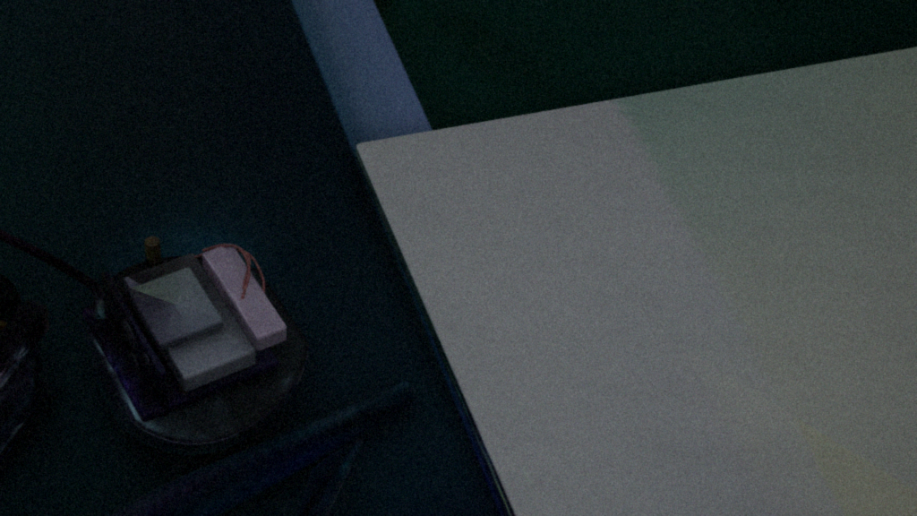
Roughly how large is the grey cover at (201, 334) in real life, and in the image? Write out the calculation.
True size ≈ 8.2 cm
Opposite edges: (103, 397), (272, 290)
Size in pixels = √((272 − 103)² + (397 − 290)²) = 200 px
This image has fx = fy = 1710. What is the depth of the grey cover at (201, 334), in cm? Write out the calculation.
Distance = focal length × true size / size in pixels = 1710 × 8.2 / 200 = 70.1 cm
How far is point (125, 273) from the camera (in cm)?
71.6
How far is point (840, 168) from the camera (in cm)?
83.4
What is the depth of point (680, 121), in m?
0.848
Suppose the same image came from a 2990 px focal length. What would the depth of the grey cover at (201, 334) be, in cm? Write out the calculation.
Distance = focal length × true size / size in pixels = 2990 × 8.2 / 200 = 122.6 cm
